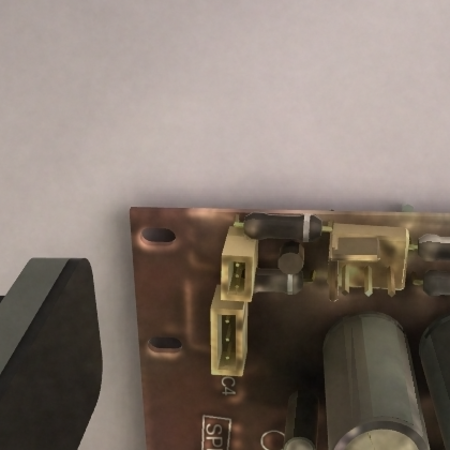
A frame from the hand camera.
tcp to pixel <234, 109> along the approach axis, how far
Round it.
approx. 5 centimetres

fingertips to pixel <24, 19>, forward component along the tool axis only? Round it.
approx. 5 centimetres

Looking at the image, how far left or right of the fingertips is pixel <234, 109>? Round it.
2 centimetres to the left

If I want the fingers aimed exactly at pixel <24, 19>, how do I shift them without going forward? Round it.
5 centimetres to the left / 3 centimetres up

